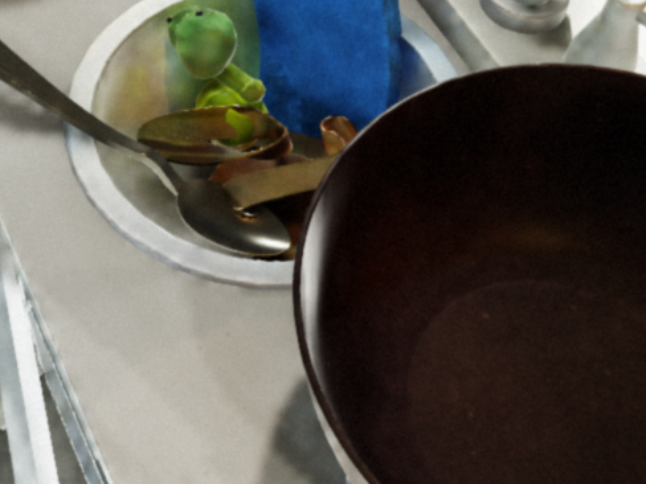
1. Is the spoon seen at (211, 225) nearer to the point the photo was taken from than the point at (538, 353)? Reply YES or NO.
NO.
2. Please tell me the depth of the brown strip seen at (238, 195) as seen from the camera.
About 0.429 meters.
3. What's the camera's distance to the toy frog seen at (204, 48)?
About 0.440 meters.
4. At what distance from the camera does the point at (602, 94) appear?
About 0.336 meters.
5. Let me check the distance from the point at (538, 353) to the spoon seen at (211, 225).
About 0.145 meters.
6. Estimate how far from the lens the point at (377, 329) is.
About 0.337 meters.
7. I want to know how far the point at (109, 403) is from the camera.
About 0.352 meters.
